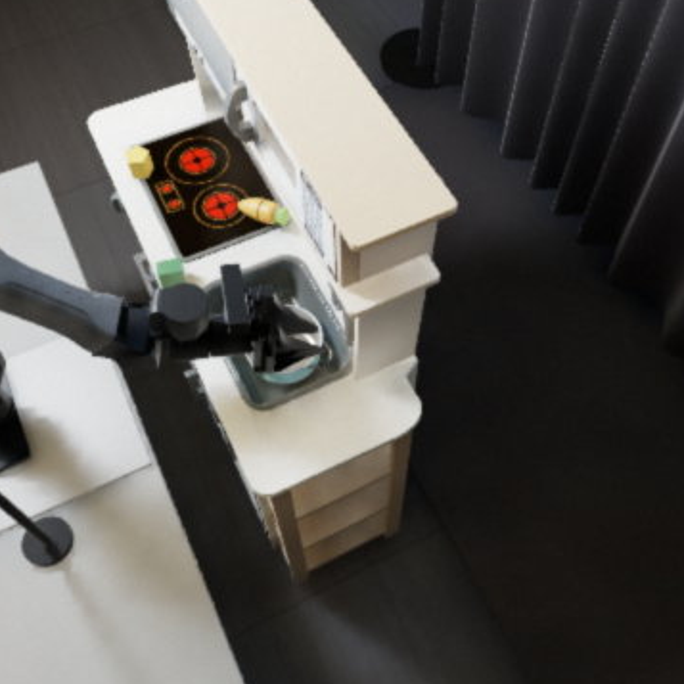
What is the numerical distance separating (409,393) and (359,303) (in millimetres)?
275

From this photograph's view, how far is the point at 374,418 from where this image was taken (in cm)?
113.8

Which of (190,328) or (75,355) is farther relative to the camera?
(75,355)

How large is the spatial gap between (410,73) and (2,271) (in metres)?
1.610

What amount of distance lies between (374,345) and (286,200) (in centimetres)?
23.7

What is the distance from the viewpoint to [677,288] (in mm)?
1770

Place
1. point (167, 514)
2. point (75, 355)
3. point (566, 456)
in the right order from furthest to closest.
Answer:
point (566, 456) → point (75, 355) → point (167, 514)

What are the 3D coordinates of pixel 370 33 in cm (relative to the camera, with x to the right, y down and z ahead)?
(8.6, -93.0, 237.2)

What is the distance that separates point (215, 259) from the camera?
128.2 centimetres

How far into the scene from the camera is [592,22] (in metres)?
1.595

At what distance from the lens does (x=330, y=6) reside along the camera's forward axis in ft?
7.993

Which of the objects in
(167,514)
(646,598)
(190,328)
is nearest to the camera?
(190,328)

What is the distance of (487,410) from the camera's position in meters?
1.741

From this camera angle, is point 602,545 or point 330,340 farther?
point 602,545

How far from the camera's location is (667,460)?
5.495ft

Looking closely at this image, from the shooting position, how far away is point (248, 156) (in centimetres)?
138.6

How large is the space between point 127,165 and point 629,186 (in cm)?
108.5

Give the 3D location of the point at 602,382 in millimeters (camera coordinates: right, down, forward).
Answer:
(584, 90, 1770)

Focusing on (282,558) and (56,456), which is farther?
(282,558)

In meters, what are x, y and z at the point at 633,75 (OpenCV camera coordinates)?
(0.600, -0.549, 1.602)

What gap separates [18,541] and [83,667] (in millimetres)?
210

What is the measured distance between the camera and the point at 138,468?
1234 mm

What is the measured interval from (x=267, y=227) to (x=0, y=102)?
1.338m
